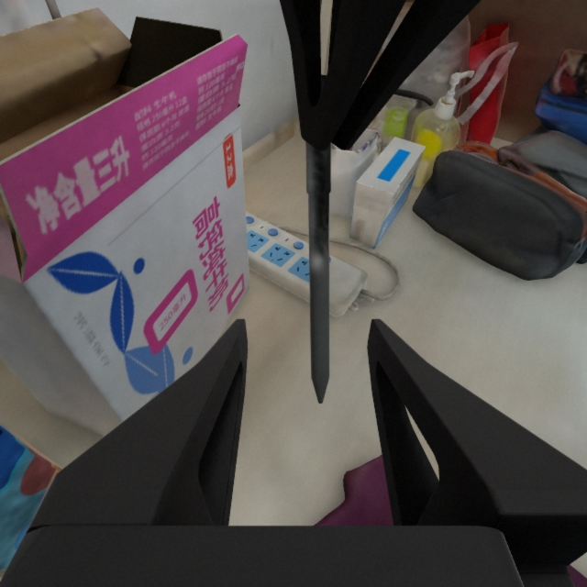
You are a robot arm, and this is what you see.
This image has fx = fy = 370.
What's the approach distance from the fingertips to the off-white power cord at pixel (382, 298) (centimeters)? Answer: I'd say 25.9 centimeters.
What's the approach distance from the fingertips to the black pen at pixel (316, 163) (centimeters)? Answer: I'd say 5.8 centimeters.
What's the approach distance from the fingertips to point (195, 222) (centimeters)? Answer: I'd say 17.5 centimeters.
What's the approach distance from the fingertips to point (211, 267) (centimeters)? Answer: I'd say 19.6 centimeters.
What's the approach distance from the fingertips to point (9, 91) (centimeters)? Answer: I'd say 16.3 centimeters.
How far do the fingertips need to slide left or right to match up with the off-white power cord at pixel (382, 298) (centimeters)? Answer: Close to 10.4 centimeters to the right.
